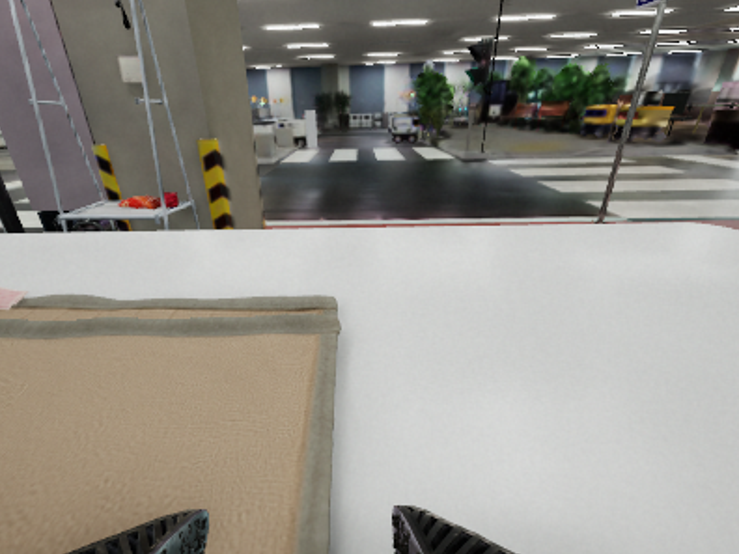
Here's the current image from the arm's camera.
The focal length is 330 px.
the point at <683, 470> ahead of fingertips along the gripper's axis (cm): 5.9
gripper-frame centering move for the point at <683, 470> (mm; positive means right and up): (154, -20)
